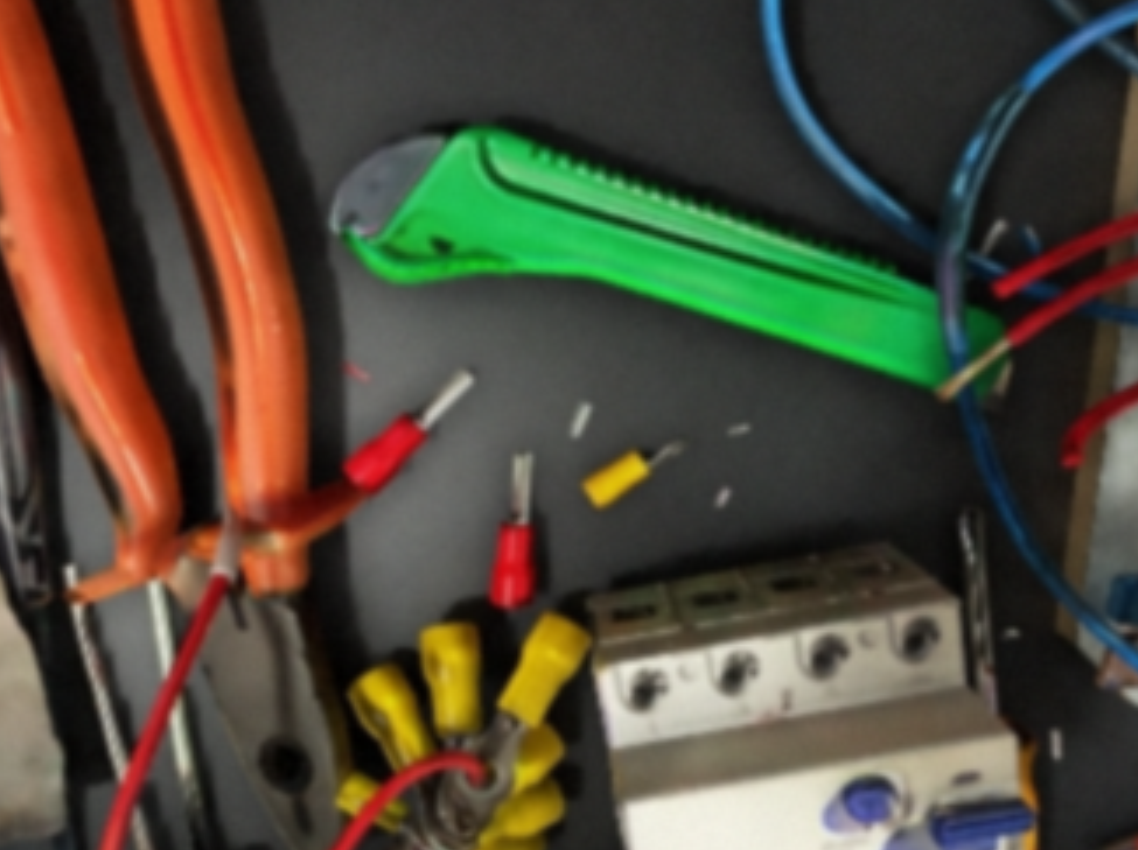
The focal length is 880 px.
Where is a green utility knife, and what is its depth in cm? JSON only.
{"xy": [800, 292], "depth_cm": 19.4}
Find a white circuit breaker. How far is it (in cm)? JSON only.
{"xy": [884, 802], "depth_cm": 16.0}
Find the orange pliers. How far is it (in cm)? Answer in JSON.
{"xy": [260, 411], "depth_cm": 19.1}
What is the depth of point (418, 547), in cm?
22.3
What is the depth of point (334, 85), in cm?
19.4
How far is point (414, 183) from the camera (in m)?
0.189
